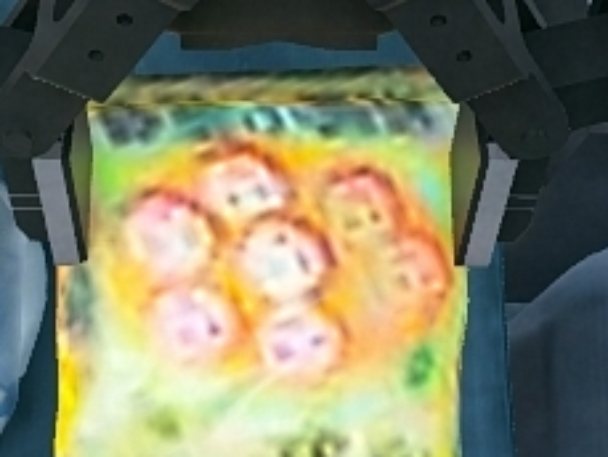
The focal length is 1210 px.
Give me the depth of the yellow green snack packet seen at column 301, row 405. Give it in mm. Digits only.
227
Estimate how far from the lens pixel column 258, row 280 is. Give it in mm. Digits only.
234
What distance separates pixel column 434, row 256 from the camera? Give it in mm. Digits only.
240
I need to know: is pixel column 43, row 360 nearer the camera than pixel column 173, row 179 is?
no
I want to know how far pixel column 280, row 197 is from the camera. Give it in mm. Digits only.
237
Length of the straight line joining pixel column 173, row 179 and the yellow green snack packet seen at column 301, row 405? Give it in mm. Digits only.
51
Where along the depth axis is pixel column 335, row 96, counting from the camera? Give it in mm. Digits only.
255
Please tell me the depth of pixel column 519, row 176 as seen from the camera. Give it in mm. Digits only.
224
